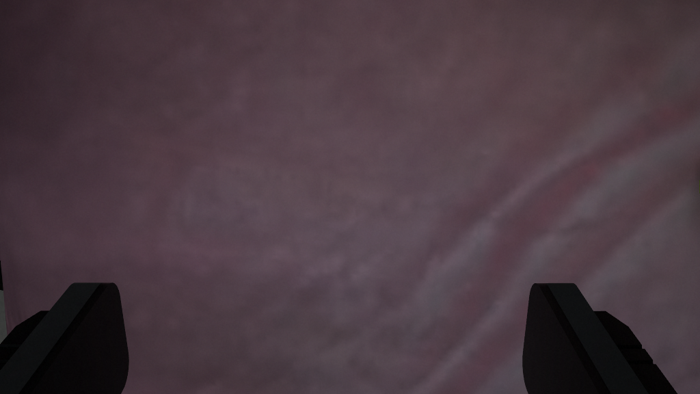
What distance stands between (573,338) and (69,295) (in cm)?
8.3

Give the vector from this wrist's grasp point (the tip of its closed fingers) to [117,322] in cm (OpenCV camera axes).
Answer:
(-3.8, 0.0, -0.5)

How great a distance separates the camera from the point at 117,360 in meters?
0.119

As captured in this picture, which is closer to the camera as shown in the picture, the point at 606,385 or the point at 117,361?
the point at 606,385

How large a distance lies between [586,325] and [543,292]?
0.036ft

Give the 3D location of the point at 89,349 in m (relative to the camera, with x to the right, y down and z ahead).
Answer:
(-0.042, 0.025, 0.106)

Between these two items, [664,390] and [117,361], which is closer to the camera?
[664,390]

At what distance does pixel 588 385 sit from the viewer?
9.0 centimetres

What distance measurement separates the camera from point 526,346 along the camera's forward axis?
0.122 metres

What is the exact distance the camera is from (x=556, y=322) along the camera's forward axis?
0.105 meters

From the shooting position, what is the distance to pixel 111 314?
4.57 inches

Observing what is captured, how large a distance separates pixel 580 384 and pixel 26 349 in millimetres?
81

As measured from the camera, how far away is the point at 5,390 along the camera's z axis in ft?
0.286

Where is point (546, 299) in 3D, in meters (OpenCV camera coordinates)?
(0.033, 0.017, 0.110)

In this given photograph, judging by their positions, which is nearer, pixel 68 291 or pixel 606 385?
pixel 606 385

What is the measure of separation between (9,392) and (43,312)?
0.028m

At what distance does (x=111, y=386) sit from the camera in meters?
0.116

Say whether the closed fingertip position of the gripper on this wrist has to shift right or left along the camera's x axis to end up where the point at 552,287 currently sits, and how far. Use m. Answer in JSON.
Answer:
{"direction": "right", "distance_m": 0.040}

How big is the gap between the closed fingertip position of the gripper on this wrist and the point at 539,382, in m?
0.040

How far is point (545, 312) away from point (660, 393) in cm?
2.2

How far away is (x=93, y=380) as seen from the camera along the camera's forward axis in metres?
0.108

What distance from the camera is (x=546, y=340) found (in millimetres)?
110

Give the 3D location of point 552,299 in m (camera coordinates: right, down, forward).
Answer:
(0.034, 0.017, 0.110)
